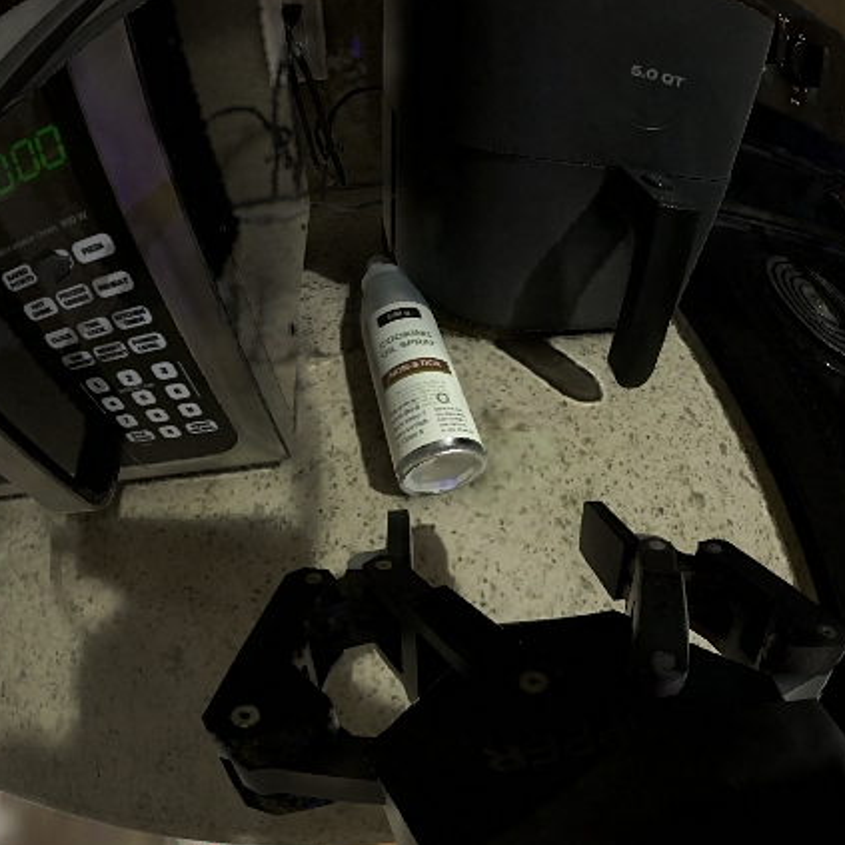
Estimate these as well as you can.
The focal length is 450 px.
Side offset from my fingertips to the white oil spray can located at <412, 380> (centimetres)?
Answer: To be in line with the white oil spray can located at <412, 380>, the fingertips should slide 2.9 cm to the left.
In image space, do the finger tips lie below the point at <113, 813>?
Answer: No.
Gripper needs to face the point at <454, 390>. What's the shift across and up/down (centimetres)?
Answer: Getting the TCP in line with the point at <454, 390> takes 0.5 cm to the left and 3.6 cm up.
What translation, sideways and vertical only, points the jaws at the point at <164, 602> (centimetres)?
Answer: The alignment correction needed for the point at <164, 602> in the gripper's frame is 18.6 cm to the left and 8.1 cm down.
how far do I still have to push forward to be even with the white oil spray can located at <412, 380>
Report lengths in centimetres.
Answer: Along the tool axis, the white oil spray can located at <412, 380> sits beyond the tool tip by 10.2 cm.
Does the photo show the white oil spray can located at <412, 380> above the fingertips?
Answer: Yes.
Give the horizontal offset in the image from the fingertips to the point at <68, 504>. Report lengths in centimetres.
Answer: The arm's lateral step to align the jaws with the point at <68, 504> is 20.9 cm to the left.
